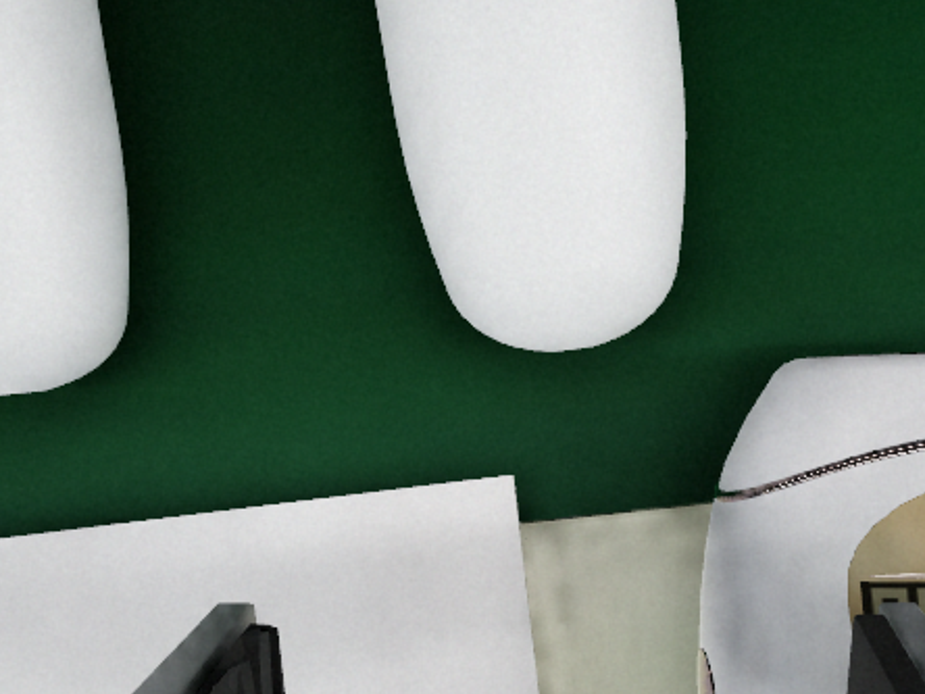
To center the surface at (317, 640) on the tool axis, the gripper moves 4.8 centimetres left and 2.9 centimetres down.
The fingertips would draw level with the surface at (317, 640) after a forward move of 6.6 centimetres.
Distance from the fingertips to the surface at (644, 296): 7.4 centimetres.
